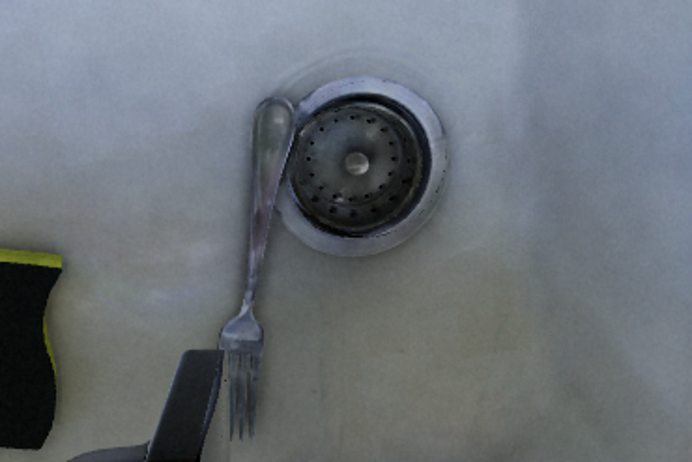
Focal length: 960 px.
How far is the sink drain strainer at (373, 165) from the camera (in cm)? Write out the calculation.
Actual size ≈ 8.3 cm
Endpoints: (289, 165), (422, 165)
Size in pixels = 422 − 289 = 133 px
Depth = focal length × actual size / size in pixels = 960 × 8.3 / 133 = 59.9 cm
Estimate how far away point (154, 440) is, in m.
0.120
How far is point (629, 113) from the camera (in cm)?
49.4
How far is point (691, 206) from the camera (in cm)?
46.0
